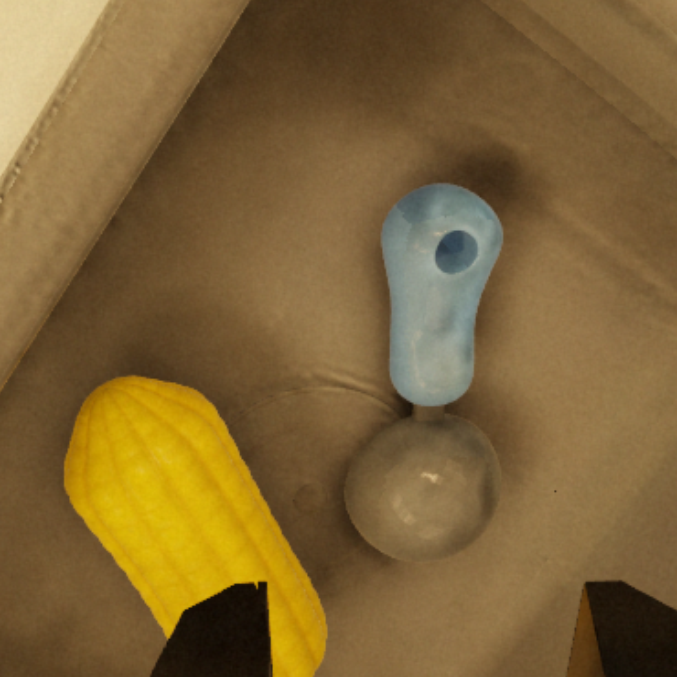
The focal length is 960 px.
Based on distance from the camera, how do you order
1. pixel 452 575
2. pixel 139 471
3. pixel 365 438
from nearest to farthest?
pixel 139 471 < pixel 365 438 < pixel 452 575

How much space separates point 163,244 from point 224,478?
1.89 inches

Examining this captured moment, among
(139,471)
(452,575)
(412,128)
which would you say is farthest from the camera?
(452,575)

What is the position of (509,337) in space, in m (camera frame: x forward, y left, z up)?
(0.218, -0.039, 0.000)

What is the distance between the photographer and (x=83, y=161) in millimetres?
115

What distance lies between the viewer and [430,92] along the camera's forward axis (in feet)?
0.634

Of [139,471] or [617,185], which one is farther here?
[617,185]

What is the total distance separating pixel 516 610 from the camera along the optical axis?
0.794 ft

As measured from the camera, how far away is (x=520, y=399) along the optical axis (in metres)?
0.225

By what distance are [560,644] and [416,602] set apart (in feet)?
0.117

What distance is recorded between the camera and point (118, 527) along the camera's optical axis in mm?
178

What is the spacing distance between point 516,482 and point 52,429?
10.9 centimetres

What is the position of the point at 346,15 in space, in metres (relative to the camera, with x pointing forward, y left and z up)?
(0.184, -0.002, 0.062)

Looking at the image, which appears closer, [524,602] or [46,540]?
[46,540]

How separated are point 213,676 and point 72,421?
109 mm

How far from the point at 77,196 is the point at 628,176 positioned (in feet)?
0.444

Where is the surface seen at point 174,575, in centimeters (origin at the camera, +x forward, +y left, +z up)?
(18.4, 3.1, -4.5)

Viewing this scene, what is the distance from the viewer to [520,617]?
0.791 ft

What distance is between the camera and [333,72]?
187 mm

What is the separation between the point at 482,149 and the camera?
200mm

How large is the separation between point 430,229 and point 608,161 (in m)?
0.052

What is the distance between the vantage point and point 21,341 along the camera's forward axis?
12.3cm

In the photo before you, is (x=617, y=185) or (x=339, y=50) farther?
(x=617, y=185)
